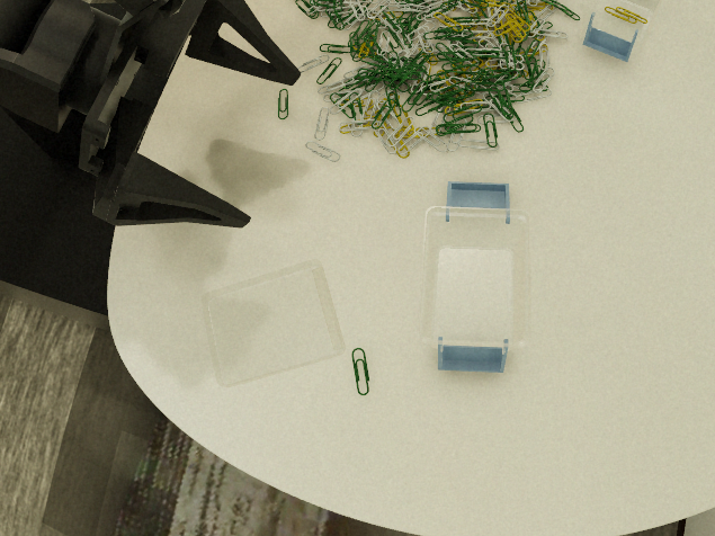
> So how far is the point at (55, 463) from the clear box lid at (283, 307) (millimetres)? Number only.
877
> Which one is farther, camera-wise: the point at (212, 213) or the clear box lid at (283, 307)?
clear box lid at (283, 307)
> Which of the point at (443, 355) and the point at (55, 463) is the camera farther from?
point at (55, 463)
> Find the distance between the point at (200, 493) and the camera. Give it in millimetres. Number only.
905
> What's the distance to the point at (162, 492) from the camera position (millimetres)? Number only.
913
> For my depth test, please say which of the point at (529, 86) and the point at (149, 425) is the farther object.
point at (149, 425)
